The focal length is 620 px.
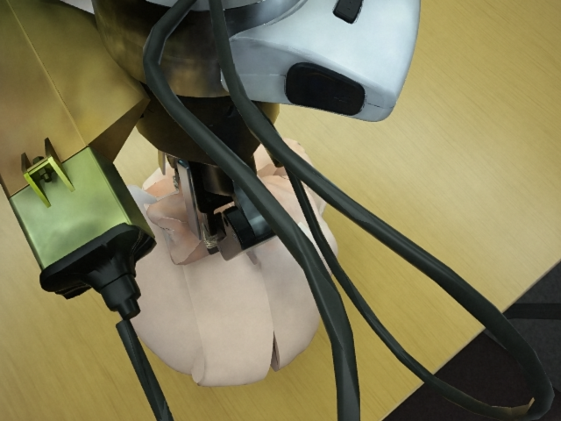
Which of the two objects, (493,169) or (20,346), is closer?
(20,346)

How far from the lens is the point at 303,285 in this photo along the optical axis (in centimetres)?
42.1

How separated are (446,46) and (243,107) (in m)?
0.61

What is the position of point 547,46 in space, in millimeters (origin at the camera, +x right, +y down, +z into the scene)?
(313, -193, 725)

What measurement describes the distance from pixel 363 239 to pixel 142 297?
25.5 cm

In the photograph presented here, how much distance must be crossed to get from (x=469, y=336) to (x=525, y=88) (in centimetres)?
30.4

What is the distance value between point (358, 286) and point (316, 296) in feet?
1.46

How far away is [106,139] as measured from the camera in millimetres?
229

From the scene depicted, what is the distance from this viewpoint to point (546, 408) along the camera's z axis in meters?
0.16

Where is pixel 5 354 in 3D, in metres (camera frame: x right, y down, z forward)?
(-0.229, 0.120, 0.515)

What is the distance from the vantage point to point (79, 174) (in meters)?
0.22

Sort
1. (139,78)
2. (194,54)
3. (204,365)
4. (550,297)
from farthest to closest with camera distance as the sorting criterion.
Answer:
(550,297)
(204,365)
(139,78)
(194,54)

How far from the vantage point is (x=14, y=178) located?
222 millimetres

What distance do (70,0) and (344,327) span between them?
0.53 metres

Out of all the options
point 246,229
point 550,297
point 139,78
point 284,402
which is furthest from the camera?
point 550,297

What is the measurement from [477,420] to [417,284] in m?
0.27

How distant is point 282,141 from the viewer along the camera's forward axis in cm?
14.8

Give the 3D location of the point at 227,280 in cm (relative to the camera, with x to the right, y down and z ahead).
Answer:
(-3.5, 4.6, 41.2)

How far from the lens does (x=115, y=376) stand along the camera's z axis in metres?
0.51

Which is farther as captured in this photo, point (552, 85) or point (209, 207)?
point (552, 85)

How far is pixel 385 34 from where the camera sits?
23.3 centimetres

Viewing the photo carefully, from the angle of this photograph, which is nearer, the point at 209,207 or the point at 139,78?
the point at 139,78

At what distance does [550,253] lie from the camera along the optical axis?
0.60m
